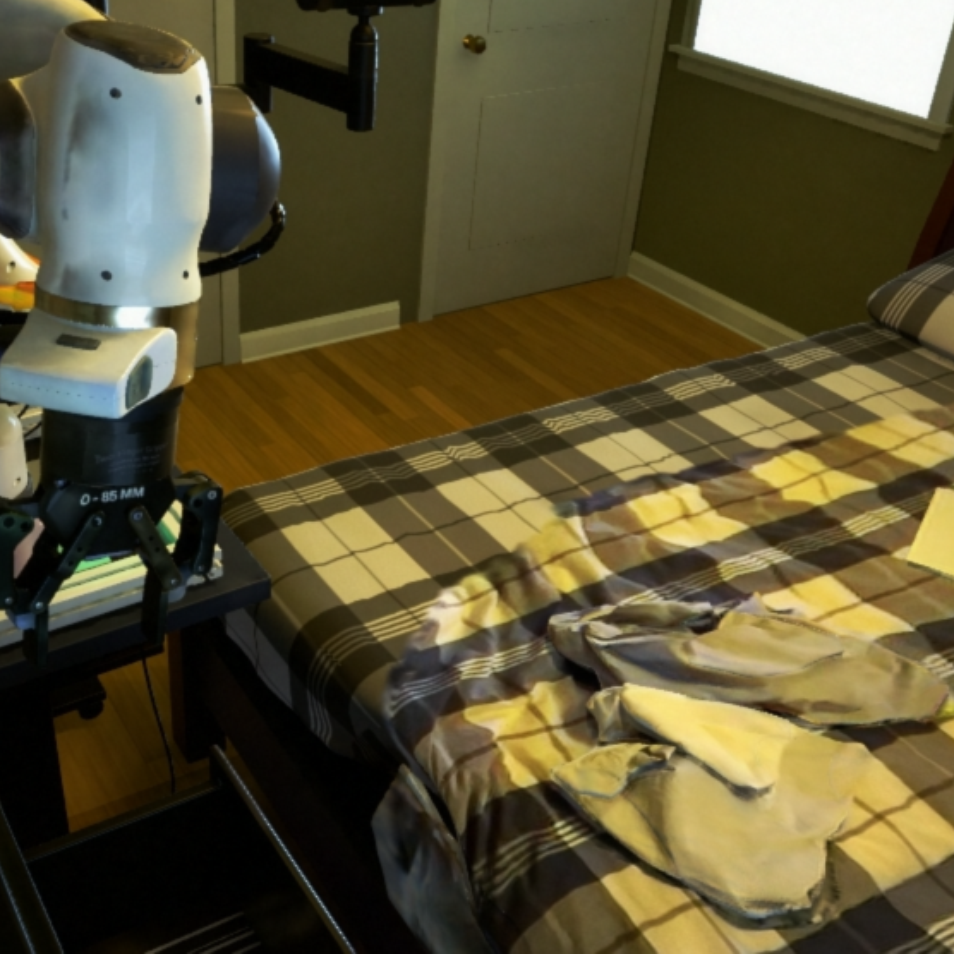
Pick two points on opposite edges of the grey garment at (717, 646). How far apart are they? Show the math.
Physical span ≈ 54.7 cm
Endpoints: (550, 618), (946, 685)
Span in the image = √((946 - 550)² + (685 - 618)²) = 402 px
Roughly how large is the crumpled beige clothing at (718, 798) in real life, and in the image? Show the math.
Physical span ≈ 29.3 cm
Endpoints: (592, 750), (826, 839)
Span in the image = √((826 - 592)² + (839 - 750)²) = 250 px
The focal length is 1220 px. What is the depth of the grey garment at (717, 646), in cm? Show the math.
Distance = focal length × physical span / span in the image = 1220 × 54.7 / 402 = 166.0 cm
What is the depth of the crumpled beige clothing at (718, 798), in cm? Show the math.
Distance = focal length × physical span / span in the image = 1220 × 29.3 / 250 = 143.0 cm
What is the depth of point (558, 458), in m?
2.232
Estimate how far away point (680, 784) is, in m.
1.466
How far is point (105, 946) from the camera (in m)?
1.150
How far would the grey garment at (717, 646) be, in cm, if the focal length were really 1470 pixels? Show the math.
Distance = focal length × physical span / span in the image = 1470 × 54.7 / 402 = 200.0 cm
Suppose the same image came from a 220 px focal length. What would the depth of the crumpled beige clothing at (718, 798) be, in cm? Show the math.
Distance = focal length × physical span / span in the image = 220 × 29.3 / 250 = 25.8 cm
